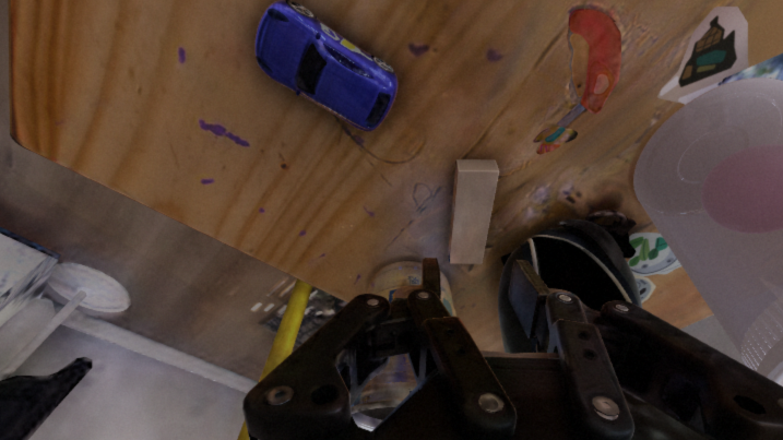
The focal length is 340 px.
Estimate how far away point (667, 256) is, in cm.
26.4
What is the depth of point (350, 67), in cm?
15.6
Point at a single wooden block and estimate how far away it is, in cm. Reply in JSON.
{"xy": [479, 174], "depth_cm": 20.0}
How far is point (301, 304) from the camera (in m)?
1.166
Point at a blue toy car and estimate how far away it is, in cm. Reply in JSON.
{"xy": [282, 46], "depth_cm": 15.4}
